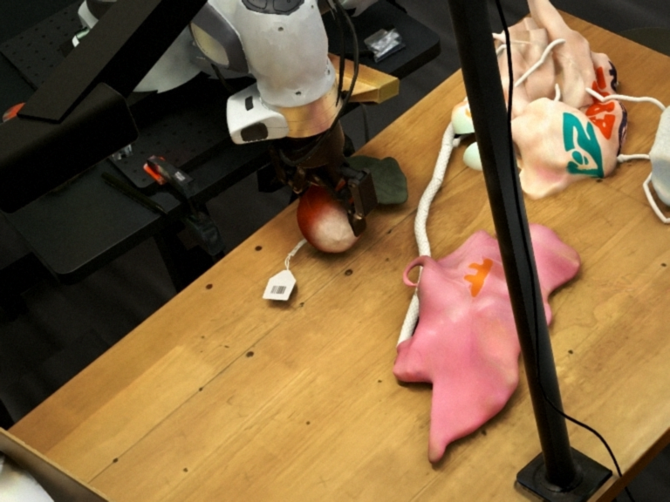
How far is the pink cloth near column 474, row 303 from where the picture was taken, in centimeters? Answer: 169 centimetres
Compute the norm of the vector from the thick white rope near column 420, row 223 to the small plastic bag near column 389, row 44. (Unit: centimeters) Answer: 34 centimetres
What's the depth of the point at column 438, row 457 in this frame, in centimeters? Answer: 160 centimetres
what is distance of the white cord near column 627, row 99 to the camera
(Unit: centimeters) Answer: 186 centimetres
